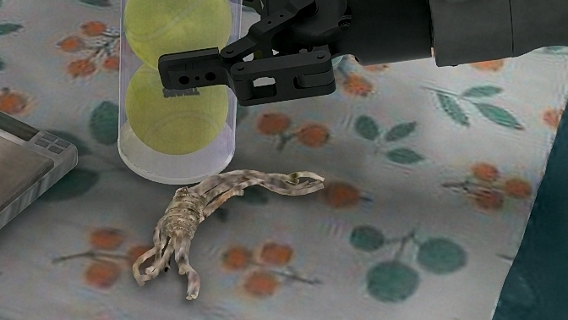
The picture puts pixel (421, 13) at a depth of 0.87 m.
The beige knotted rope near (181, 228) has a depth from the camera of 0.90 m.
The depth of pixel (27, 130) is 0.96 m.
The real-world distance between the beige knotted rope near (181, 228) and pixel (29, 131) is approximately 0.14 m.
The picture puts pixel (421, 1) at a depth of 0.86 m.
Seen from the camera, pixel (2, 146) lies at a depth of 0.94 m.
